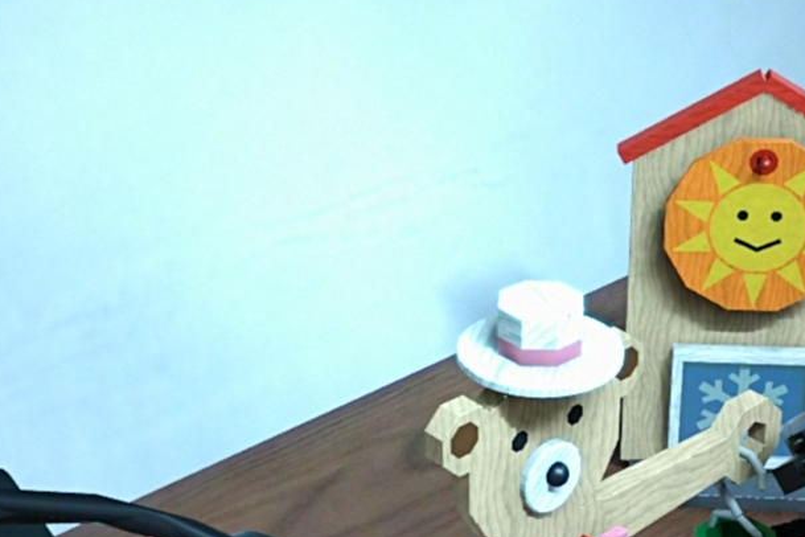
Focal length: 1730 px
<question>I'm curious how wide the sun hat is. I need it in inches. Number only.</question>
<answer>2.7</answer>
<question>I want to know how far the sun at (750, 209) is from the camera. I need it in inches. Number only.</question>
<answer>41.0</answer>
